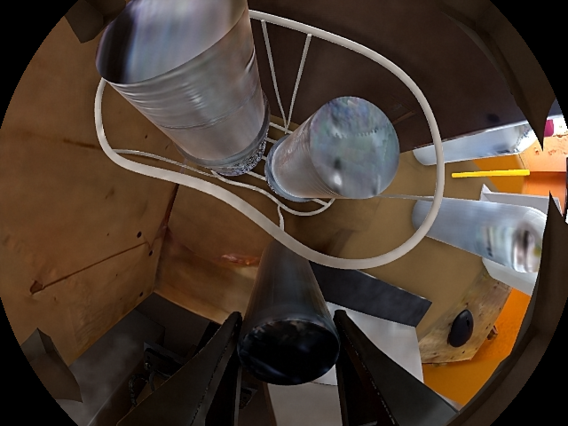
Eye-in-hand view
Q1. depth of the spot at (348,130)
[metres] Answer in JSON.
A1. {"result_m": 0.077}

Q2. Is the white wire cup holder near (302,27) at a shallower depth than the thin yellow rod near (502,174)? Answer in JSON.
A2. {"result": true}

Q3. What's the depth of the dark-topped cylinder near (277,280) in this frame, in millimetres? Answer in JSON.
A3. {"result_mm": 101}

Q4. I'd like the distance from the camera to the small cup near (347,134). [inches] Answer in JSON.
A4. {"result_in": 3.0}

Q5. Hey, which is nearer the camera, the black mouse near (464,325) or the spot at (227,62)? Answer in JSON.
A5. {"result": "spot at (227,62)"}

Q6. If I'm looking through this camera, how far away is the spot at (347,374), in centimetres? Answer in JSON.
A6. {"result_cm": 6.8}

